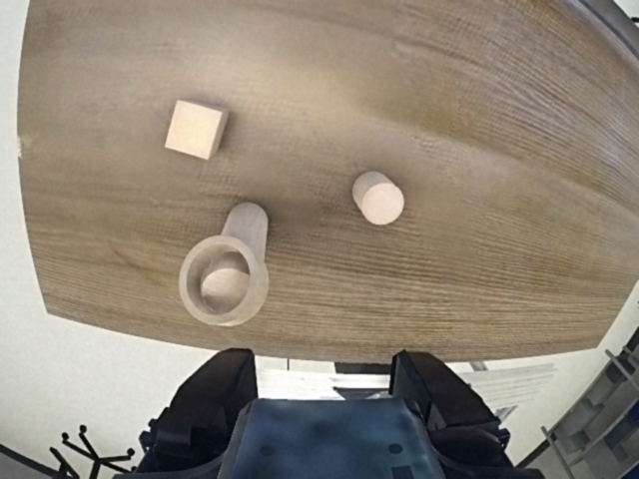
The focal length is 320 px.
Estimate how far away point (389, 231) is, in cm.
24.6
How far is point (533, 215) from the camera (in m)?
0.255
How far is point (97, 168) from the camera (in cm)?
19.7
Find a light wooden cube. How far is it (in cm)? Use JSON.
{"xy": [203, 126], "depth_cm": 17.1}
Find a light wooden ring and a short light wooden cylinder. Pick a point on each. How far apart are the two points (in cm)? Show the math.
Light wooden ring: at (257, 266), depth ≈ 13.7 cm
Short light wooden cylinder: at (383, 196), depth ≈ 20.1 cm
Offset across the image ≈ 7.9 cm
Depth offset = 20.1 − 13.7 = 6.4 cm
Total distance = √(offset across the image² + depth offset²) = √(7.9² + 6.4²) = 10.2 cm
